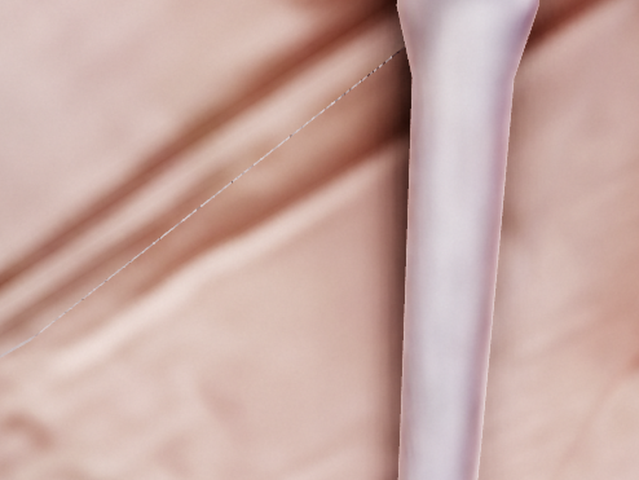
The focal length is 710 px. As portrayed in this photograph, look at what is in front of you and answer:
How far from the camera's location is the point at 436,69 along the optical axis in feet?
0.272

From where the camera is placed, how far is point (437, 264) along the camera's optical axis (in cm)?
9.0

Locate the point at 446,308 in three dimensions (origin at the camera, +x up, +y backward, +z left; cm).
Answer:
(-0.9, -9.1, -1.7)

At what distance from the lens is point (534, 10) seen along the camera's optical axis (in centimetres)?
8.2

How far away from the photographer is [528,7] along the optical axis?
0.080 meters

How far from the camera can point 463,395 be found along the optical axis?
0.095m

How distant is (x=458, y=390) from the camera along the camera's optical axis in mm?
95

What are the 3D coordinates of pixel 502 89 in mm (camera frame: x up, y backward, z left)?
(17, -84, -21)

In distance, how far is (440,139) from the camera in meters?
0.085

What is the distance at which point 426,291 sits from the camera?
0.092 metres

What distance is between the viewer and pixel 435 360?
9.4 cm

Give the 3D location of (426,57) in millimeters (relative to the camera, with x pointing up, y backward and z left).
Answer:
(20, -83, -12)
